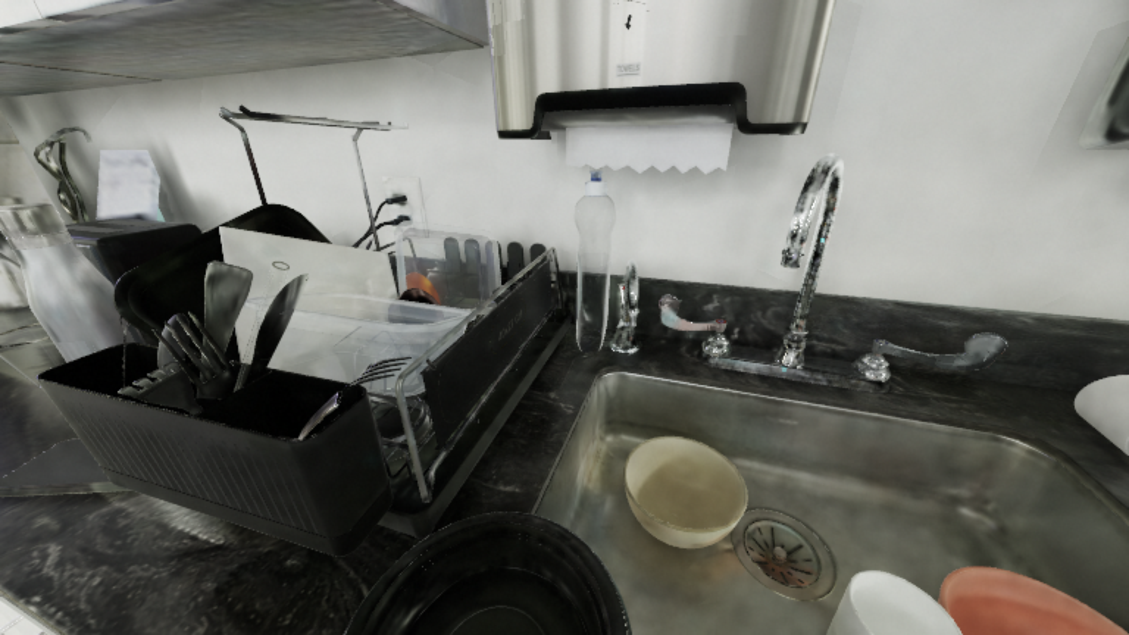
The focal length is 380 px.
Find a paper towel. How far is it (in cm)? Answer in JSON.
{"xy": [715, 137], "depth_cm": 43.0}
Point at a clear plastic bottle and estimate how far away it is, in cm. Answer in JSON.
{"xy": [593, 216], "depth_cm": 53.9}
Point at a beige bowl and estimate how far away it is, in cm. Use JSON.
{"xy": [687, 478], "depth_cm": 54.1}
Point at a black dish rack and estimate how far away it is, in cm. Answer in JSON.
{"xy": [429, 478], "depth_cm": 31.9}
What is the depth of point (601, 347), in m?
0.64
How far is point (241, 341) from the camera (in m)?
0.36
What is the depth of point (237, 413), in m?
0.27
